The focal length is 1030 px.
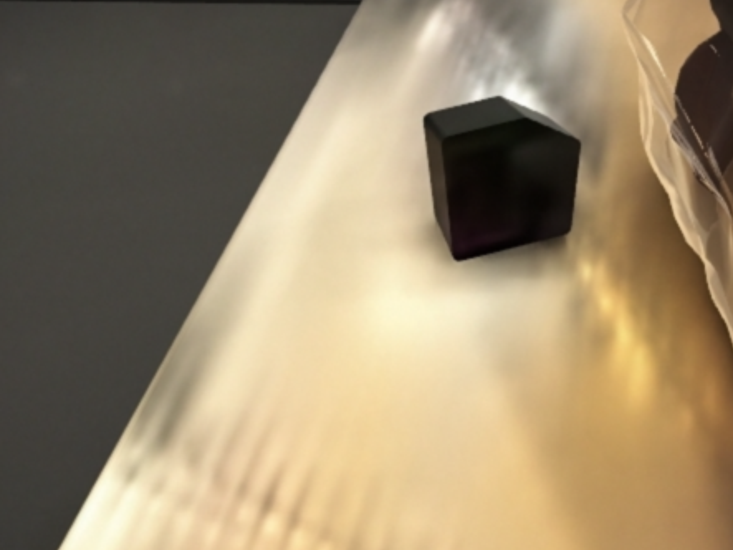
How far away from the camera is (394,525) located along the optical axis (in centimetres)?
20.7

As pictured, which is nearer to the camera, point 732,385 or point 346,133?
point 732,385

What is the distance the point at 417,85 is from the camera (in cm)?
33.8

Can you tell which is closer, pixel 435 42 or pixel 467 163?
pixel 467 163

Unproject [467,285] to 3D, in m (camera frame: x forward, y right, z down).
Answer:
(0.260, 0.026, 0.003)

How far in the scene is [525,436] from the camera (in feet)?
0.726

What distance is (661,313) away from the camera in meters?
0.246

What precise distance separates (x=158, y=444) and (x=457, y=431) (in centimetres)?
6.7

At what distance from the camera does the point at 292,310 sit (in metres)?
0.259

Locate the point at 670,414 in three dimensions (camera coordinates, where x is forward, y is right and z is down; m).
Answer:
(0.222, 0.066, 0.030)

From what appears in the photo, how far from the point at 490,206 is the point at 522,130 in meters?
0.022

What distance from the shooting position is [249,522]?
8.29 inches

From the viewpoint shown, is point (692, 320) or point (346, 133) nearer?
point (692, 320)

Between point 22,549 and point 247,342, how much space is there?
1.296 meters

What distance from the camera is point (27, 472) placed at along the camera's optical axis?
1518mm

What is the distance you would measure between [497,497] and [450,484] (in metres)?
0.010

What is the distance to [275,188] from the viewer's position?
0.986ft

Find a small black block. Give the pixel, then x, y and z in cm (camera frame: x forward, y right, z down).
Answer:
[480, 192], at (25.5, 2.8, -2.0)
